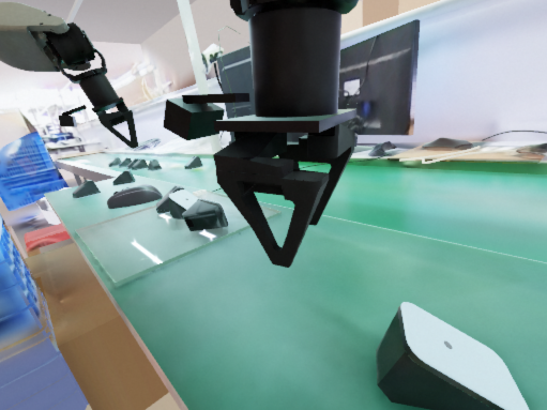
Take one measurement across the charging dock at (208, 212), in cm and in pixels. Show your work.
True span ≈ 6.8 cm
Endpoints: (183, 216), (224, 211)
Span in the image = √((224 − 183)² + (216 − 211)²) = 41 px
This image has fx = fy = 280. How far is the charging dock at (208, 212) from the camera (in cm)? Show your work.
Distance = focal length × true span / span in the image = 280 × 6.8 / 41 = 46.4 cm
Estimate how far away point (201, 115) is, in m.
0.213
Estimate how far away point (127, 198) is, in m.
0.662
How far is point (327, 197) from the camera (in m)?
0.247
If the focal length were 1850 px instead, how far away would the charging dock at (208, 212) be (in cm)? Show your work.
Distance = focal length × true span / span in the image = 1850 × 6.8 / 41 = 306.8 cm
